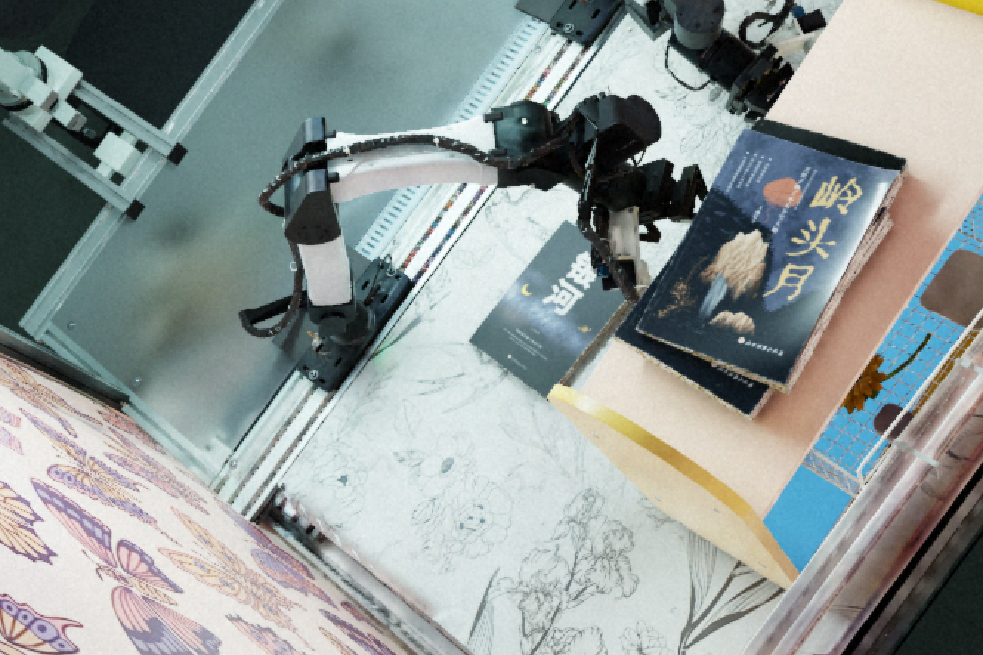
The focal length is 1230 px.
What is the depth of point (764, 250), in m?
1.07
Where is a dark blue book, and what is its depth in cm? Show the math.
Pixel: (787, 228)
Opposite edges: (712, 363), (823, 152)
Span in pixels = √((823 - 712)² + (363 - 152)²) = 238 px
Actual span ≈ 21.2 cm
Depth = focal length × actual span / span in pixels = 1230 × 21.2 / 238 = 109.6 cm
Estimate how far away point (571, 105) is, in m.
1.72
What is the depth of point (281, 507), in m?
1.76
